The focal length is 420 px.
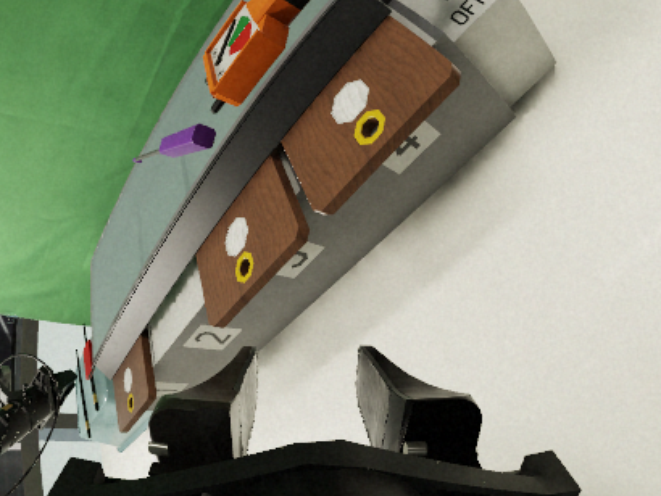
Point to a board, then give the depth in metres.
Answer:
(133, 403), 0.410 metres

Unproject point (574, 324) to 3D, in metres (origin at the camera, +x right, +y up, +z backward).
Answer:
(0.159, -0.045, -0.235)

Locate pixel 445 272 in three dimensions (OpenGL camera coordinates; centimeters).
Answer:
(9.0, -1.8, -31.5)

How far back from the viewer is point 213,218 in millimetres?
335

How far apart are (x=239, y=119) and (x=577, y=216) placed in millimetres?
252

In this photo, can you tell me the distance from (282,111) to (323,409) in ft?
0.87

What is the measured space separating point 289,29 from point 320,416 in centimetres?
33.5

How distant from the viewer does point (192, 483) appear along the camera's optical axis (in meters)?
0.08

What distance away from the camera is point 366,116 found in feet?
0.78

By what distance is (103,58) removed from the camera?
422mm

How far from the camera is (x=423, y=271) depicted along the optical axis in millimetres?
330

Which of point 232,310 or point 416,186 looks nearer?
point 232,310

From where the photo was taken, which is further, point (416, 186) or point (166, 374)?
point (166, 374)

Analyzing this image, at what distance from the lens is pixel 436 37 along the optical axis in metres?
0.23

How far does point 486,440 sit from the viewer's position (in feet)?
0.84

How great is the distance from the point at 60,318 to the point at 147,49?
0.62 metres

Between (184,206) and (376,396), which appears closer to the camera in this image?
(376,396)

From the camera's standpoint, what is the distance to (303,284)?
0.38 m
